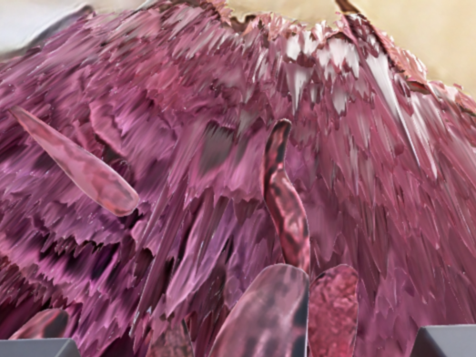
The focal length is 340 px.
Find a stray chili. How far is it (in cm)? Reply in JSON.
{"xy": [287, 198], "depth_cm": 23.5}
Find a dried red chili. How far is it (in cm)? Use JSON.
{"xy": [65, 149], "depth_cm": 20.6}
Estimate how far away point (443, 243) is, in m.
0.241
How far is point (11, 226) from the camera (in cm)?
20.9
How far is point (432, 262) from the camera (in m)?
0.236
